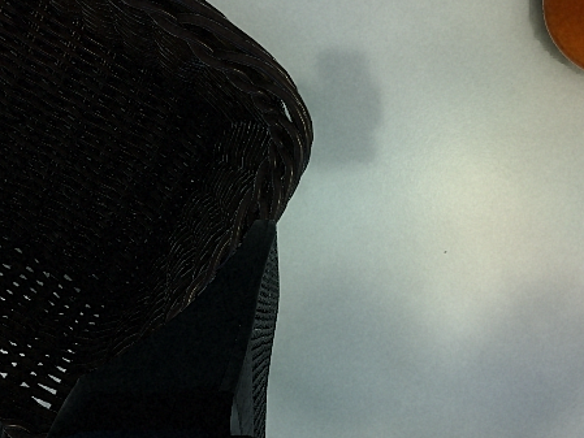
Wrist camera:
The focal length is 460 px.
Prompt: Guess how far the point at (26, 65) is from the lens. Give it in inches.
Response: 9.0 in

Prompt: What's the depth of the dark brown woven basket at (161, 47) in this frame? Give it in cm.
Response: 18.9 cm

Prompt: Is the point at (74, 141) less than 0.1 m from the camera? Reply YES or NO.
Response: NO

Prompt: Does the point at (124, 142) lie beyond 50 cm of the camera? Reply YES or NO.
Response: NO

